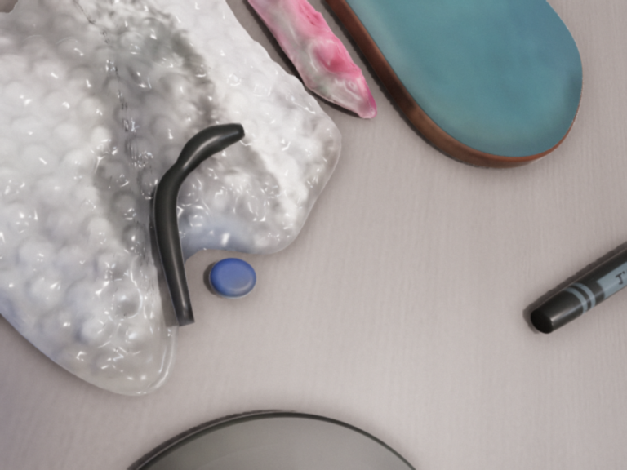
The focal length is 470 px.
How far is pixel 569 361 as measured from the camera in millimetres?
174

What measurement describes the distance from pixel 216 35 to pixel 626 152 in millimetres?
189

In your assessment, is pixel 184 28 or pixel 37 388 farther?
pixel 184 28

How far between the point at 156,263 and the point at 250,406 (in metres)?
0.05

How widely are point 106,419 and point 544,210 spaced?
17.3 cm

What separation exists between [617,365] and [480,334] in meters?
0.06

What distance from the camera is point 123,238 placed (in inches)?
5.05

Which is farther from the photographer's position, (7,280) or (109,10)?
(109,10)

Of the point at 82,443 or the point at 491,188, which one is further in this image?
the point at 491,188

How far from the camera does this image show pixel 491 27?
20.1cm

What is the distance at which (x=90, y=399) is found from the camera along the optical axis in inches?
4.91

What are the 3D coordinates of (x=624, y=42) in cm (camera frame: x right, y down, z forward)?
(16.0, -9.9, 24.2)

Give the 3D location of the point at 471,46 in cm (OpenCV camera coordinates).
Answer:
(6.5, -7.7, 19.4)

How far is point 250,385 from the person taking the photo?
138 mm

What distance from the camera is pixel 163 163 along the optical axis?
138 mm

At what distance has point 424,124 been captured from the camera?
0.586 ft

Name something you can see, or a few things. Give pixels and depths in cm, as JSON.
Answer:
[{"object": "black curved rod", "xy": [180, 171], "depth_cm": 13.5}, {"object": "pink wrapper", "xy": [329, 57], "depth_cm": 17.5}, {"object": "black marker", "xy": [577, 298], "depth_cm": 17.0}, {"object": "blue cap", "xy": [228, 274], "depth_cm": 13.9}]

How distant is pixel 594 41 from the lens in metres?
0.23
